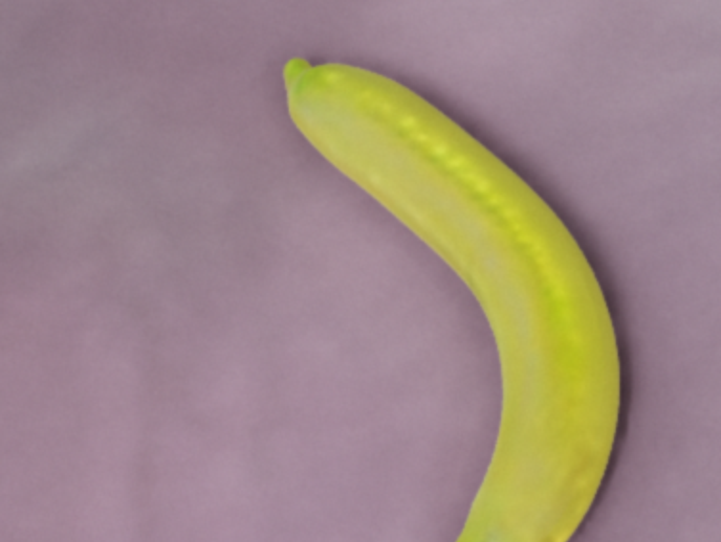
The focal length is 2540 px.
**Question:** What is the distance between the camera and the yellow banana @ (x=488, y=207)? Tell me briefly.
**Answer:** It's 29.6in away.

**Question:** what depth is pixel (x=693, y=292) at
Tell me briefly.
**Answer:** 30.0in from the camera.

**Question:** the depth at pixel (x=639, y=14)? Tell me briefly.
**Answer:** I'd say 31.7in.

